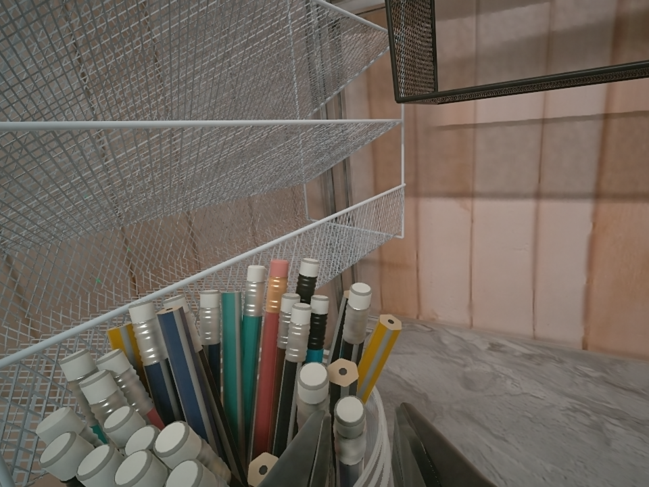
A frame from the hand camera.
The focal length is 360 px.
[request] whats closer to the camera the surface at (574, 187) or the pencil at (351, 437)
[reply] The pencil at (351, 437)
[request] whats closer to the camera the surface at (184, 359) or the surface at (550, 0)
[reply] The surface at (184, 359)
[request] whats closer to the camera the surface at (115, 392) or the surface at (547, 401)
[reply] The surface at (115, 392)
